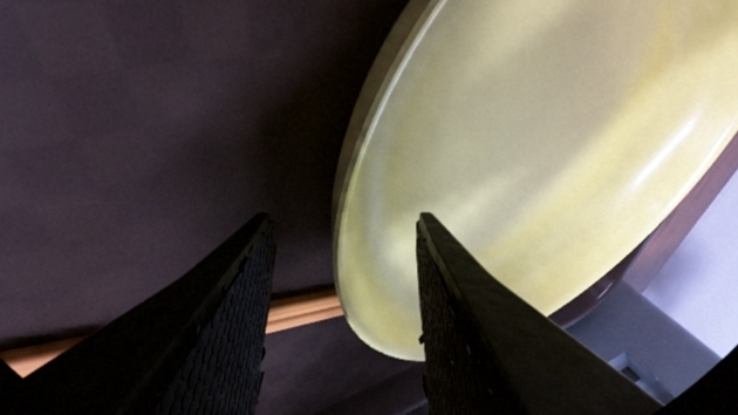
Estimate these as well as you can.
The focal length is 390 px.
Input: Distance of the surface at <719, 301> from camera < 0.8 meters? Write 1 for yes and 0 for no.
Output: 1
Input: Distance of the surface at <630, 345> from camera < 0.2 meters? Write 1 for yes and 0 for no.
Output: 0
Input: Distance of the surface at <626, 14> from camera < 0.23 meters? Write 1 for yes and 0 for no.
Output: 1
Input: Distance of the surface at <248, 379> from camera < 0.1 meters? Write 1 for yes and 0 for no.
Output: 1
